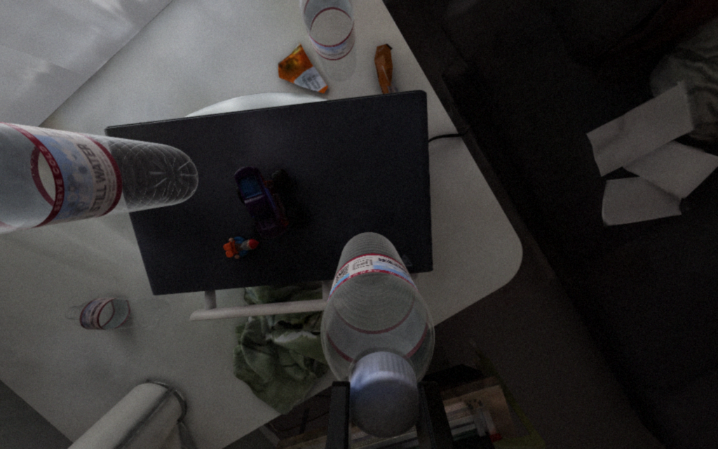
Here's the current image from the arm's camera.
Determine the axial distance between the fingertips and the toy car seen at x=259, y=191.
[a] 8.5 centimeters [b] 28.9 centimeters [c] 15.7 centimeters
[c]
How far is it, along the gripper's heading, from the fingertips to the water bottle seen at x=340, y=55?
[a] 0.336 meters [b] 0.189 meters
[a]
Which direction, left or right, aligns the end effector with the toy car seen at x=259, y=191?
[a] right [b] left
[b]
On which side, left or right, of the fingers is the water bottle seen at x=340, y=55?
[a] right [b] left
[b]
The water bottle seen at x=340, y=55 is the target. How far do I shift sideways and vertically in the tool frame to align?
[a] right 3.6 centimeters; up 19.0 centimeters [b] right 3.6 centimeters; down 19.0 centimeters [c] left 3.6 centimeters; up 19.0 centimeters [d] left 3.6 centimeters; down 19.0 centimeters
[c]
